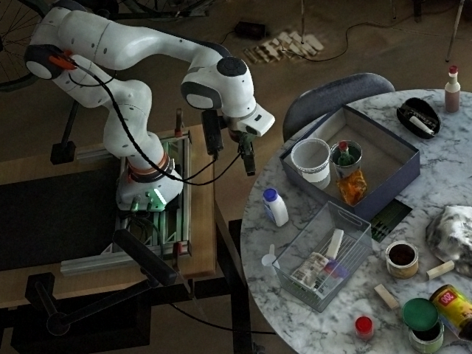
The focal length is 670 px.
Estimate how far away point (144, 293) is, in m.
2.63
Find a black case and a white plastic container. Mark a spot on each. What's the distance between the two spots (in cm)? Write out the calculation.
Black case: pixel (414, 105), depth ~ 216.7 cm
White plastic container: pixel (311, 165), depth ~ 210.9 cm
Gap across the image ~ 38.9 cm
Depth gap = 216.7 - 210.9 = 5.8 cm
Total distance = sqrt(gap across the image**2 + depth gap**2) = sqrt(38.9**2 + 5.8**2) = 39.3 cm
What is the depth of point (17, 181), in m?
2.44
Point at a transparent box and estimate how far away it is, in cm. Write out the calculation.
Pixel: (324, 227)
Opposite edges: (298, 233), (351, 276)
Size in the image = sqrt((351 - 298)**2 + (276 - 233)**2) = 68 px
True size ~ 19.0 cm
Depth = focal length * true size / size in the image = 670 * 19.0 / 68 = 187.2 cm
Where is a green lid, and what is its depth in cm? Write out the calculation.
Pixel: (411, 314)
Opposite edges: (402, 314), (438, 314)
Size in the image = 438 - 402 = 36 px
True size ~ 8.8 cm
Depth = focal length * true size / size in the image = 670 * 8.8 / 36 = 163.8 cm
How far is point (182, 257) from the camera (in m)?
2.07
